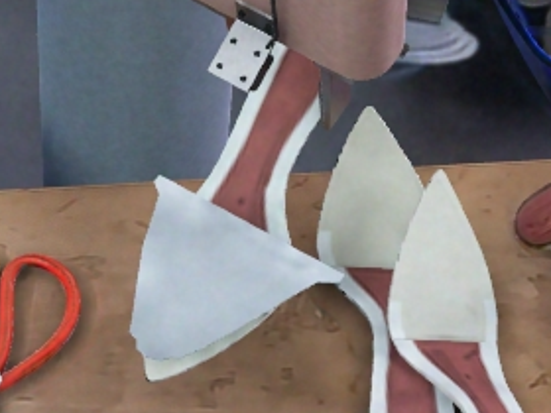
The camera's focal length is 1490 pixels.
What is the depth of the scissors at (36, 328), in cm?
93.9
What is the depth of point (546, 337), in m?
1.020
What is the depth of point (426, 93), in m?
2.224
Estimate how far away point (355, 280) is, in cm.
102.7
